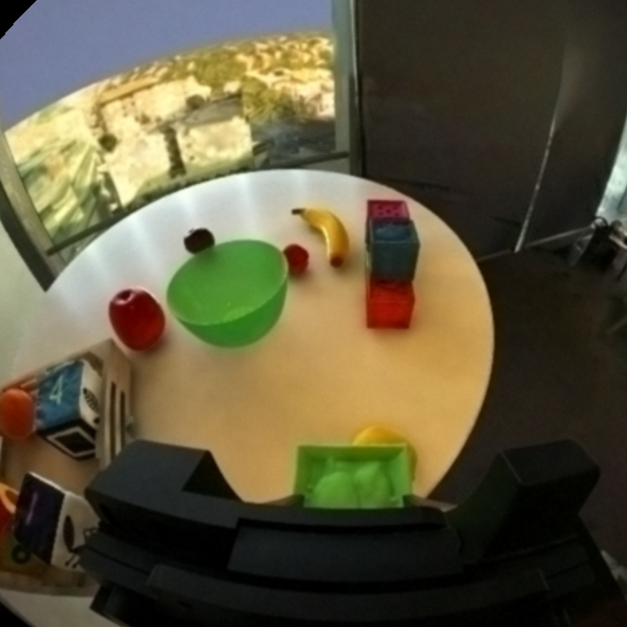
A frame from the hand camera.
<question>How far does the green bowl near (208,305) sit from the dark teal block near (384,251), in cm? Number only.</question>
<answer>24.7</answer>
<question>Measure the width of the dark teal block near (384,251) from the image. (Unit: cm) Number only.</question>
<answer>5.6</answer>
